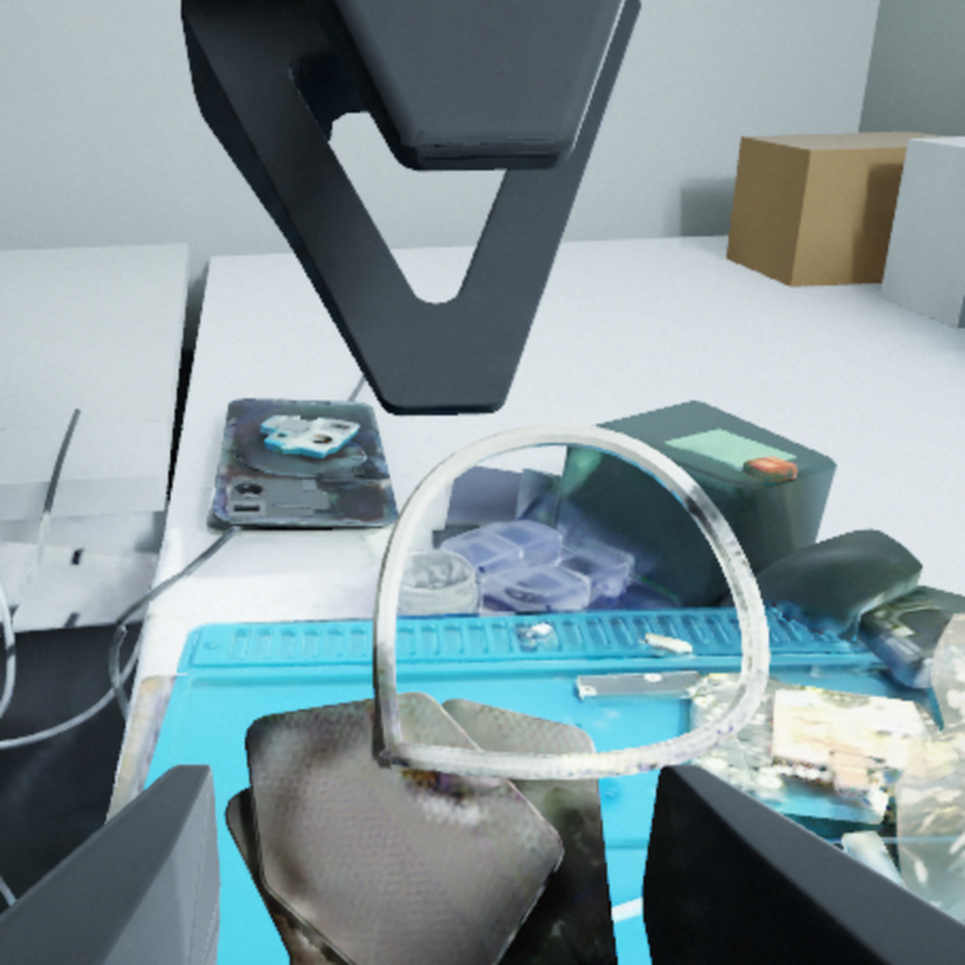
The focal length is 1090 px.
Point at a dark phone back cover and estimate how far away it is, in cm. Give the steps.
Location: (295, 501)
Edges: (219, 461), (387, 466)
Size in the image = sqrt((387 - 219)^2 + (466 - 461)^2) = 168 px
Real size: about 7.6 cm
Distance = focal length * real size / size in the image = 1090 * 7.6 / 168 = 49.3 cm
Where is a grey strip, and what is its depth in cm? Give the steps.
Location: (593, 691)
Edges: (579, 689), (700, 684)
Size in the image = sqrt((700 - 579)^2 + (689 - 684)^2) = 121 px
Real size: about 3.0 cm
Distance = focal length * real size / size in the image = 1090 * 3.0 / 121 = 27.0 cm
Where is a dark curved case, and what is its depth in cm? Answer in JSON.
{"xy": [808, 589], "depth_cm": 30.1}
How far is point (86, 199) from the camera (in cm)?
98.4
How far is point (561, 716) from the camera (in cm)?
26.4
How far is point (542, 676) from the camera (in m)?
0.280
